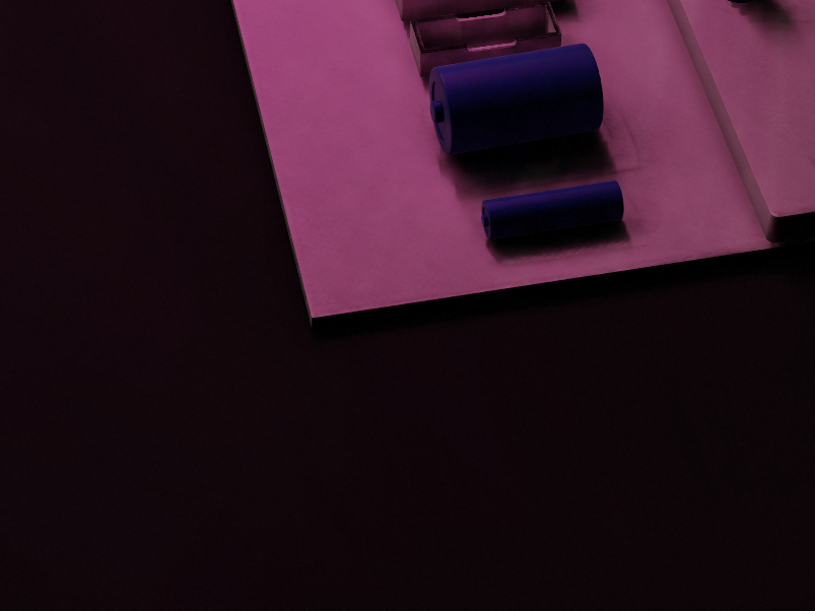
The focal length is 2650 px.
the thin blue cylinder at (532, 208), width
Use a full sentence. The true width of the thin blue cylinder at (532, 208) is 0.014 m.
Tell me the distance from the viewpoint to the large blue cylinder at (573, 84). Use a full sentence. Along the camera's viewing axis, the large blue cylinder at (573, 84) is 0.962 m out.
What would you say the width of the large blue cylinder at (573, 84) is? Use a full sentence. To fit around the large blue cylinder at (573, 84), the fingers should spread 0.032 m.
